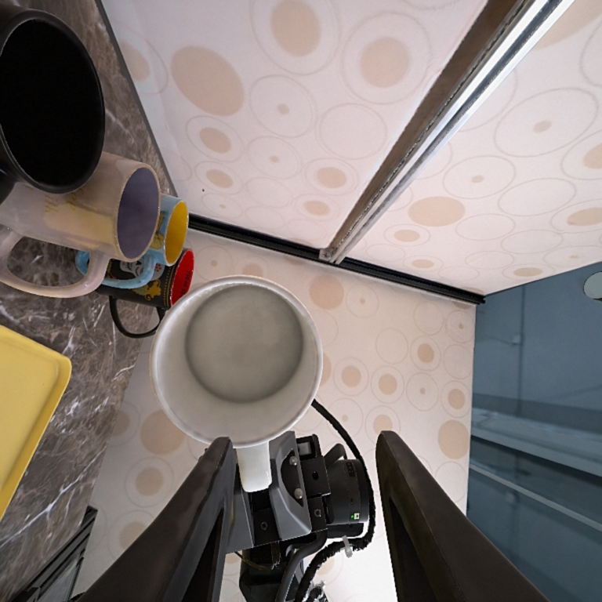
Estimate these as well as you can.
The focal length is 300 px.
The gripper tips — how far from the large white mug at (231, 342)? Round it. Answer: roughly 13 cm
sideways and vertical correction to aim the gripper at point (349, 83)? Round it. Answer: 6 cm to the right and 17 cm up
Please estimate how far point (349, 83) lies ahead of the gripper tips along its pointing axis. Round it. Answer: roughly 41 cm
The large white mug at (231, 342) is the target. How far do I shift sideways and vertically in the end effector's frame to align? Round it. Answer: 5 cm to the left and 4 cm down
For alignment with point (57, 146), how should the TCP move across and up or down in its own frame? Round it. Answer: 17 cm to the left and 9 cm up
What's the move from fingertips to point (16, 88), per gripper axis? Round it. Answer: 19 cm to the left, 12 cm up and 17 cm forward
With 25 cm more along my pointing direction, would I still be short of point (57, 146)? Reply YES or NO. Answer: NO
